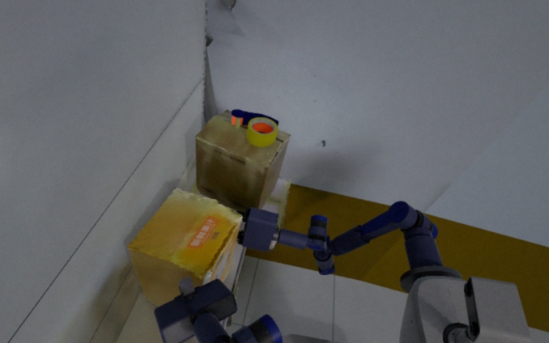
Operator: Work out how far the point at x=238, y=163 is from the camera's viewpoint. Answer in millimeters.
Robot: 907 millimetres
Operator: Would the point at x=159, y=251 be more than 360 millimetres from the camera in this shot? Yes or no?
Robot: Yes
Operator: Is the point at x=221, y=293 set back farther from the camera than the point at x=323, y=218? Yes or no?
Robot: No
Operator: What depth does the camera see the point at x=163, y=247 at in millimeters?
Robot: 680 millimetres
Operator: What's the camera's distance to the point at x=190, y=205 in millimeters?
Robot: 780 millimetres
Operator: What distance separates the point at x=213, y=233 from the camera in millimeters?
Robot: 737 millimetres
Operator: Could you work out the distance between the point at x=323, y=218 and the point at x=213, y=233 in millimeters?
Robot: 349 millimetres
